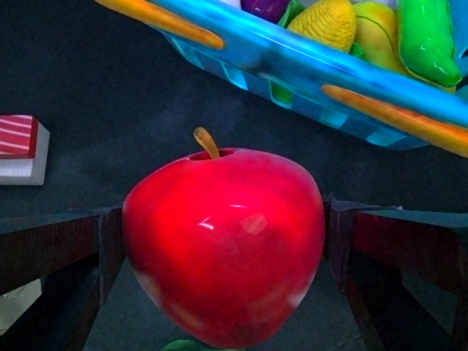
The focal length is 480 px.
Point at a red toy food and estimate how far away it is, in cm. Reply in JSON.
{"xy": [217, 216], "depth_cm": 10.9}
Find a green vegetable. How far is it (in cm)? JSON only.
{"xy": [420, 36], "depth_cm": 26.3}
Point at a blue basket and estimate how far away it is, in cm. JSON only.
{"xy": [364, 107], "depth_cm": 19.9}
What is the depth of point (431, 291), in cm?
29.6
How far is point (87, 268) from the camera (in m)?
0.125
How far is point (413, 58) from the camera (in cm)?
26.7
